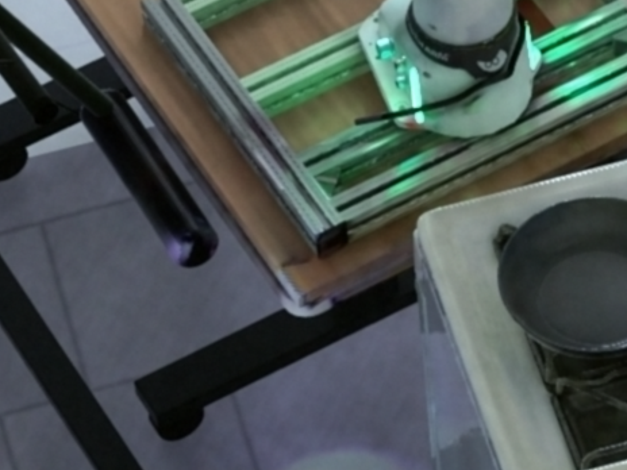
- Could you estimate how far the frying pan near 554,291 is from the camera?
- around 4.4 m
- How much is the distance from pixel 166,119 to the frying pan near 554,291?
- around 0.6 m
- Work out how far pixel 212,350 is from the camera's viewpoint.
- around 5.5 m
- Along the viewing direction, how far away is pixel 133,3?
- around 4.9 m
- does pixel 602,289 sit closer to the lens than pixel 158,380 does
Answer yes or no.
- yes
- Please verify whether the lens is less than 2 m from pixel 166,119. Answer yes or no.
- no
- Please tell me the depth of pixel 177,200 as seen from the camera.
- around 4.7 m
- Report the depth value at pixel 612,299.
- around 4.4 m
